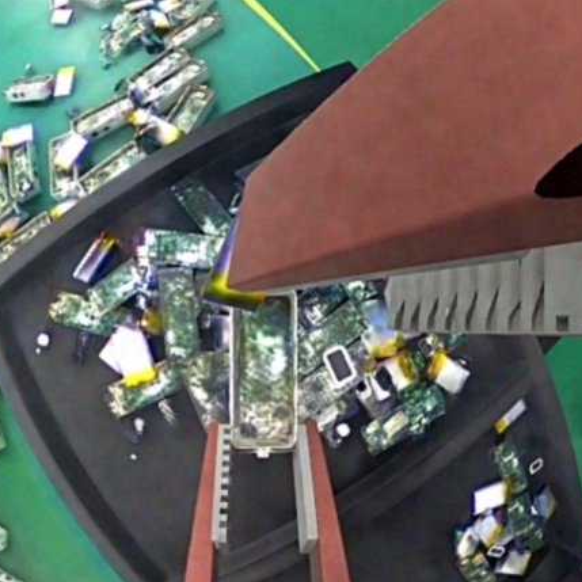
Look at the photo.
1. Which is the closer of the two, point (537, 109) or the board at (167, 312)?
point (537, 109)
2. Tell me the distance between the camera and point (253, 328). Answer in cm.
12.4 centimetres
3. For my depth test, please say which of point (518, 503) and the open electronic assembly at (151, 71) is the farther object.
the open electronic assembly at (151, 71)
4. What's the length of the vector from the open electronic assembly at (151, 71) to the board at (167, 312) in cm?
22.8 centimetres
5. please estimate depth for point (238, 425)
Answer in cm.
12.4 centimetres
6. Give the 3D distance separating point (537, 109) and point (253, 328). Answer in cm.
11.6 centimetres
7. Please report the distance between the lens and point (475, 497). Answer in cm.
18.4 centimetres
